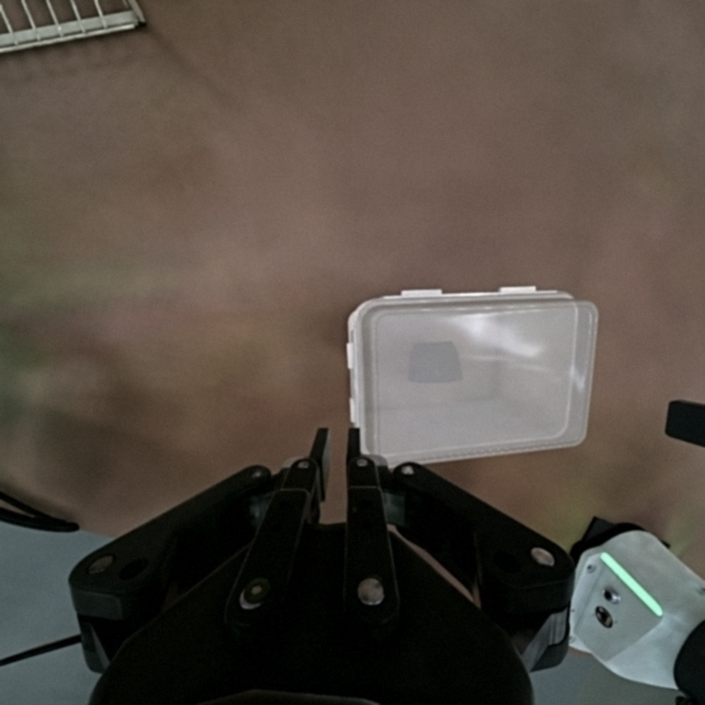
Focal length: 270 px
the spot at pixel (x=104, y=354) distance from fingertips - 0.313 m.
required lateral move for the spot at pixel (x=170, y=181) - Left.
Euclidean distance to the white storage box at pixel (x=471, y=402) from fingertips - 0.129 m.
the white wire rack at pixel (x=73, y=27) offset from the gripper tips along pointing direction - 0.146 m.
